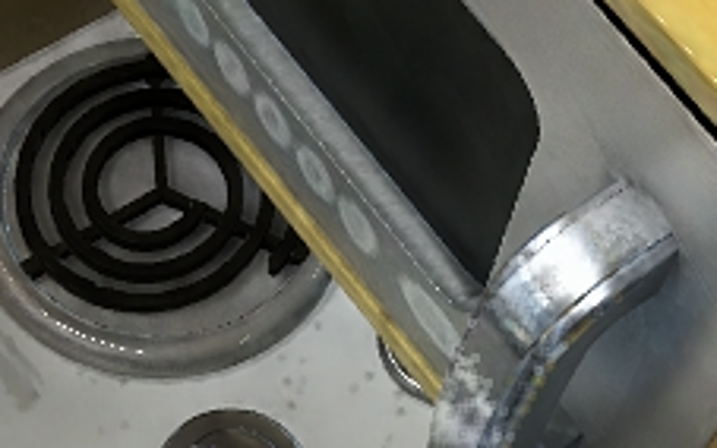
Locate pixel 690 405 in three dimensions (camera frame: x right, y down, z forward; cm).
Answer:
(6.2, 3.4, 40.8)

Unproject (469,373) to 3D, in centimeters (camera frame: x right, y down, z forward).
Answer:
(2.0, 2.7, 40.0)

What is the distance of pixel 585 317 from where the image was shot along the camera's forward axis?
1.235ft

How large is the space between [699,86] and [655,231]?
1.59 inches

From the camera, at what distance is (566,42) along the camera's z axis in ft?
1.236

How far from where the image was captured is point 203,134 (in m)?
0.792

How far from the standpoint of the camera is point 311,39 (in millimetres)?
492

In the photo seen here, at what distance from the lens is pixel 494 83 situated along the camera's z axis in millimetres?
428

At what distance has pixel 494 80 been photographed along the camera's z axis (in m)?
0.428

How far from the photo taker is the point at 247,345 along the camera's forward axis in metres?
0.765

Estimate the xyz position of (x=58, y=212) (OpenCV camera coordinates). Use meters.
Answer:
(-0.103, -0.004, 0.771)

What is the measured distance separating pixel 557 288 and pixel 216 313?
15.94 inches

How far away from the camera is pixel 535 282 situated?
37.8cm

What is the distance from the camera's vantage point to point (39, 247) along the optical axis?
30.10 inches
